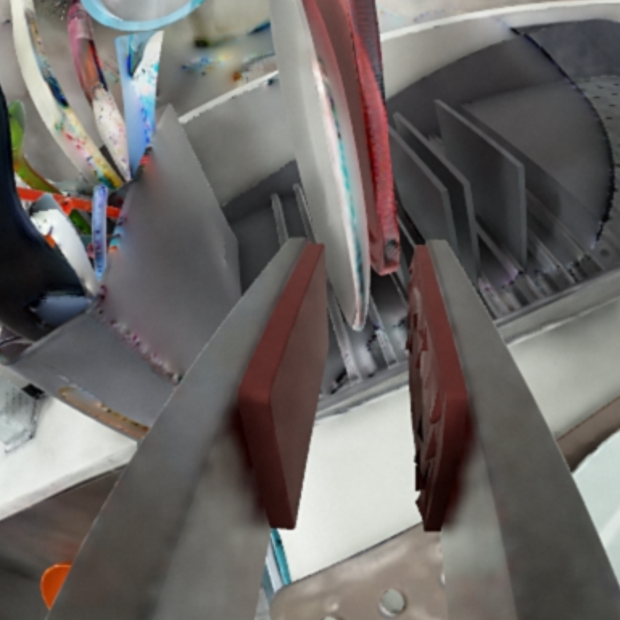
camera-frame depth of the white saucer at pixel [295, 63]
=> 0.214m
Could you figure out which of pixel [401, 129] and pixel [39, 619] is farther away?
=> pixel [39, 619]
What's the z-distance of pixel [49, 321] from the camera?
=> 0.117m
